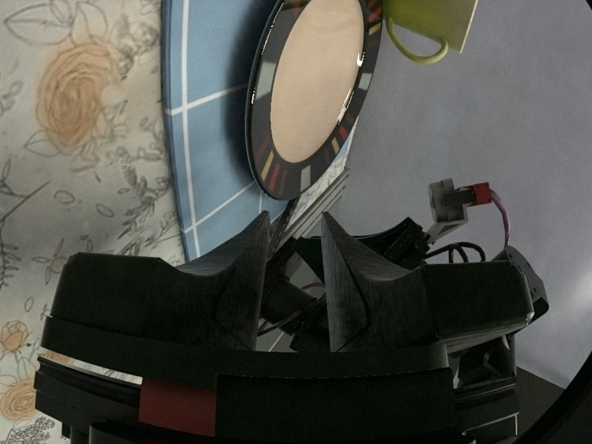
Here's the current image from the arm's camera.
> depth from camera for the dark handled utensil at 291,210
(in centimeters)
about 31 cm
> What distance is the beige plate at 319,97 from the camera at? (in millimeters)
about 239 mm
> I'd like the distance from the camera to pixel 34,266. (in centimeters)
about 9 cm
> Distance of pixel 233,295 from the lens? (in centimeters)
about 8 cm
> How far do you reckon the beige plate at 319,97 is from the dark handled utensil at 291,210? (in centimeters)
about 12 cm
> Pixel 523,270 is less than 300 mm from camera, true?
yep
